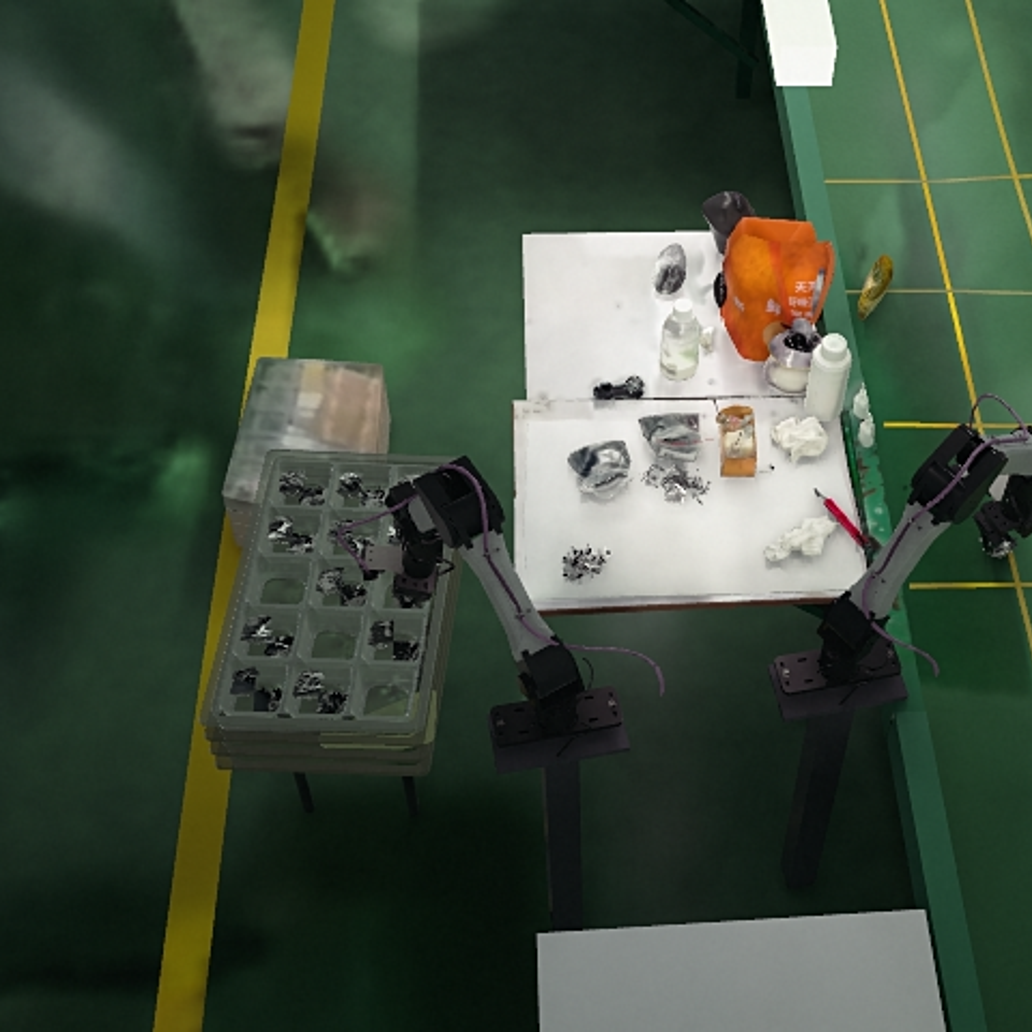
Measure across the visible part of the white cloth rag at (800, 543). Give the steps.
Actual size ≈ 12.2 cm
Edge pixels: (777, 560), (832, 522)
Size in the image = √((832 − 777)² + (560 − 522)²) = 67 px
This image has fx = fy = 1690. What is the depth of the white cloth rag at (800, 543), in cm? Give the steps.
Distance from the camera = focal length × actual size ÷ size in the image = 1690 × 12.2 ÷ 67 = 307.7 cm
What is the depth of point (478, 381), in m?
4.041
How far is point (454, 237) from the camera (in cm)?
431.5
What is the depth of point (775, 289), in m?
3.120
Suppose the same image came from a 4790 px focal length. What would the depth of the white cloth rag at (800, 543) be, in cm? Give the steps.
Distance from the camera = focal length × actual size ÷ size in the image = 4790 × 12.2 ÷ 67 = 872.2 cm
